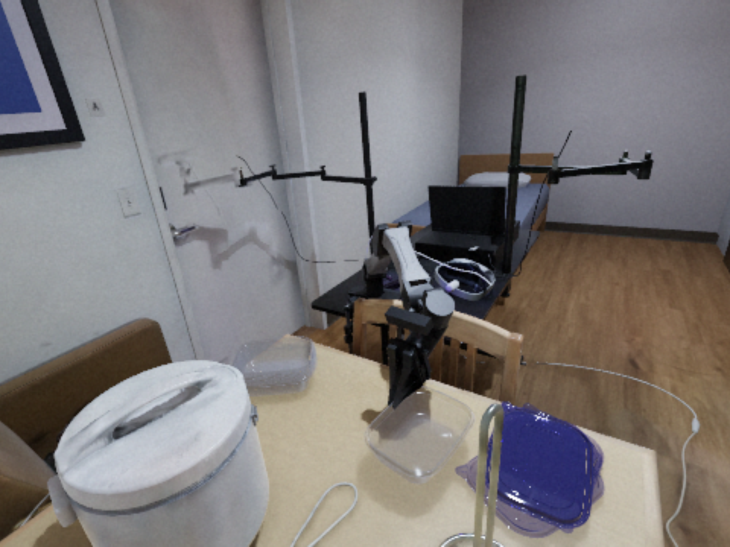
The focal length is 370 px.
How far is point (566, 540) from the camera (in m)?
0.559
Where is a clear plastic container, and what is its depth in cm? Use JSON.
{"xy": [402, 432], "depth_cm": 74.4}
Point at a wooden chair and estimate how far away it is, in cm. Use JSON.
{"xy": [484, 335], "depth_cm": 93.3}
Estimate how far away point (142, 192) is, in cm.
149.9
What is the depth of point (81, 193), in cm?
132.9
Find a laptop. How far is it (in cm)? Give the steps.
Pixel: (466, 207)
Edges: (430, 209), (504, 212)
Span in pixels = sqrt((504 - 430)^2 + (212 - 209)^2) = 74 px
Actual span ≈ 32.9 cm
Distance = focal length * actual span / span in pixels = 370 * 32.9 / 74 = 164.5 cm
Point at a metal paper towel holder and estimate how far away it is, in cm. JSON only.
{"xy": [476, 543], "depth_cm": 46.2}
